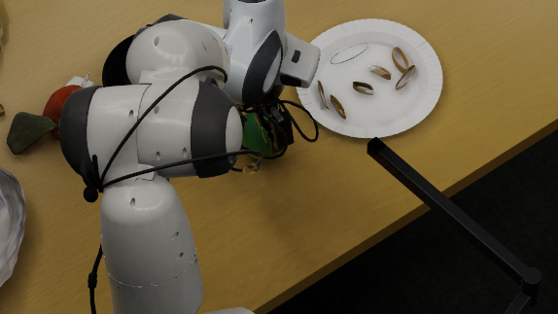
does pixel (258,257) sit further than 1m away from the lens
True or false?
True
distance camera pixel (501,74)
Approximately 3.35m
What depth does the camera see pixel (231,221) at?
Approximately 3.21m
